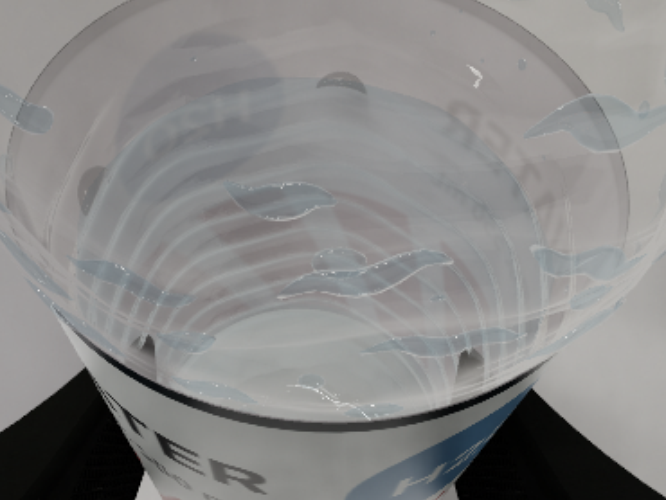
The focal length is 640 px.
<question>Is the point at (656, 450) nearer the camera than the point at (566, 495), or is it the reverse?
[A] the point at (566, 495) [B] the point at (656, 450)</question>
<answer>[A]</answer>
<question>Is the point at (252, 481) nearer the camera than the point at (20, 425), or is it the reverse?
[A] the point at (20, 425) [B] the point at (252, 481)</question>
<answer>[B]</answer>
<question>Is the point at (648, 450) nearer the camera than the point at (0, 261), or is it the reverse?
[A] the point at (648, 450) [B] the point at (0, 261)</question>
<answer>[A]</answer>
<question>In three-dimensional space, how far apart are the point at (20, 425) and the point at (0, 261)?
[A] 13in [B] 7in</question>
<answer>[A]</answer>
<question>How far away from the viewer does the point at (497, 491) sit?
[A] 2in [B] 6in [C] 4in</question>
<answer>[C]</answer>
